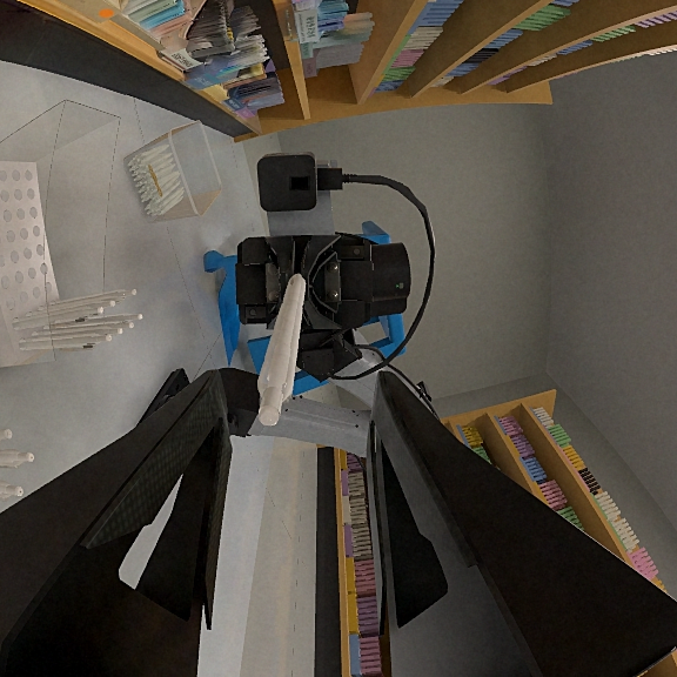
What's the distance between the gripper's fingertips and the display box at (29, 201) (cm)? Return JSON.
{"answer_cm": 23.1}

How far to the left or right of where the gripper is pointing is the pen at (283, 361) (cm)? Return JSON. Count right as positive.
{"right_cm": -0.3}

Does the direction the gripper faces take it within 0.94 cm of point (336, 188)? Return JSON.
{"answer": false}

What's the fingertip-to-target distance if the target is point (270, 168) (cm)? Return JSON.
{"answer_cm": 19.8}

